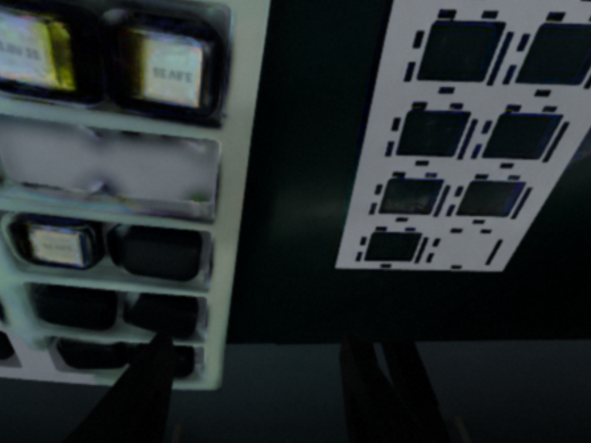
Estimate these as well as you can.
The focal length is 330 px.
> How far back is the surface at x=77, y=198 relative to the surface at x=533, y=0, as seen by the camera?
The distance from the camera to the surface at x=77, y=198 exceeds that to the surface at x=533, y=0 by 3.2cm.
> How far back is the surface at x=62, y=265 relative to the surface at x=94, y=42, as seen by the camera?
The distance from the camera to the surface at x=62, y=265 exceeds that to the surface at x=94, y=42 by 7.1cm.
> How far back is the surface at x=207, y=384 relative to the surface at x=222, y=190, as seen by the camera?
The distance from the camera to the surface at x=207, y=384 exceeds that to the surface at x=222, y=190 by 11.8cm.
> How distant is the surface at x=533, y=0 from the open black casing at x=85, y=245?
From the open black casing at x=85, y=245 to the surface at x=533, y=0 it is 24.9cm.
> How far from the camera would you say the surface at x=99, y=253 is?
The range from the camera to the surface at x=99, y=253 is 19.5cm.
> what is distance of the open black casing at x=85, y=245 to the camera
The estimated depth of the open black casing at x=85, y=245 from the camera is 18.4cm.
